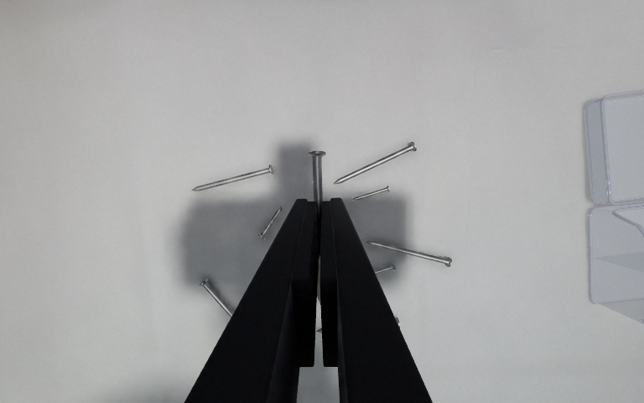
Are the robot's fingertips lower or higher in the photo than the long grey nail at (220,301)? higher
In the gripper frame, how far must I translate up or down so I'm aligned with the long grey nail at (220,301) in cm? down: 8.0 centimetres
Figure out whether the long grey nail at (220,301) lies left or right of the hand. left
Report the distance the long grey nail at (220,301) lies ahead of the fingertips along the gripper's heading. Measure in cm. 4.4 centimetres
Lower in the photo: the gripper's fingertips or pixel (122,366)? pixel (122,366)
